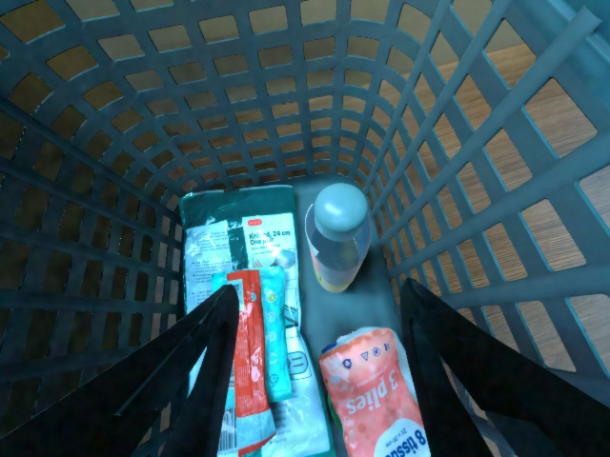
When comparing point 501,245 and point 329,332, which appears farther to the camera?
point 501,245

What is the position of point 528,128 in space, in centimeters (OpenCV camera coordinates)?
(8.7, -3.9, 9.1)

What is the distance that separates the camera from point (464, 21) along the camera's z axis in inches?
14.77

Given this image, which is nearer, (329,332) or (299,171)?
(329,332)

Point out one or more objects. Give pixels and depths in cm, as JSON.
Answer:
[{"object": "container", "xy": [339, 264], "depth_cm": 15.2}, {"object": "grey plastic basket", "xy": [582, 59], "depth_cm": 7.2}]

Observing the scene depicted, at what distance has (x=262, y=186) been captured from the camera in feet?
1.01

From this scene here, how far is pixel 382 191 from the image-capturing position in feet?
0.77

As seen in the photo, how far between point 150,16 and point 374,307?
0.30 meters

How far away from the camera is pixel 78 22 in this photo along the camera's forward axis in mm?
145

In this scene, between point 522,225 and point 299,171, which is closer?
point 522,225

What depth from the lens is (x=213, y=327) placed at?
76 millimetres

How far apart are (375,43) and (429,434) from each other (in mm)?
471

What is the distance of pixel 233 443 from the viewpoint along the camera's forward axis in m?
0.20

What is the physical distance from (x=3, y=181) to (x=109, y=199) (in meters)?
0.15

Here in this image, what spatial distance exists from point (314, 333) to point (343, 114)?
0.23 m

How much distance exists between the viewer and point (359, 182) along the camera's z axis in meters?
0.35

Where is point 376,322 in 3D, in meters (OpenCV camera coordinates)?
(0.078, 0.101, 0.252)

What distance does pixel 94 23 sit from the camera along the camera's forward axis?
147 millimetres
